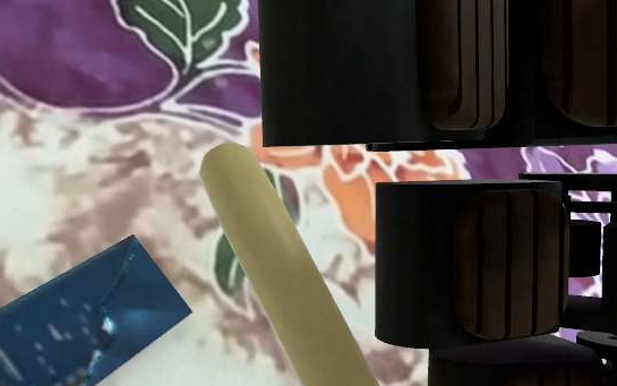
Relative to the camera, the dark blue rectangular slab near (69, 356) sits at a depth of 0.171 meters.
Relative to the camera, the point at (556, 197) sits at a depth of 0.085 meters.
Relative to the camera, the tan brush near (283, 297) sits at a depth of 0.096 meters.
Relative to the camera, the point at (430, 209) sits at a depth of 0.080 meters.
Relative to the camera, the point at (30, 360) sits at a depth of 0.167 meters.
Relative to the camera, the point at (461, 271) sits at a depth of 0.080 meters.
